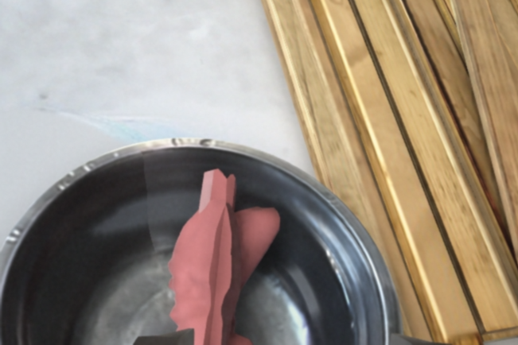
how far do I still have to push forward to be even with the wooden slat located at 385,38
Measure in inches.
Close to 11.4 inches.

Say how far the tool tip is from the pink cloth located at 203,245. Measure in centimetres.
Around 9.9 centimetres to the pink cloth located at 203,245.

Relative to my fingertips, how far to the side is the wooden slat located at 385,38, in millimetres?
For the wooden slat located at 385,38: 78 millimetres to the right.

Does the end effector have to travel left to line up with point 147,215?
Yes

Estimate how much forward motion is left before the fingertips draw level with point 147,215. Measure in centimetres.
Roughly 14.1 centimetres ahead of the tips.

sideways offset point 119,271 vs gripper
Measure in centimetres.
8.9 centimetres to the left to line up with point 119,271.

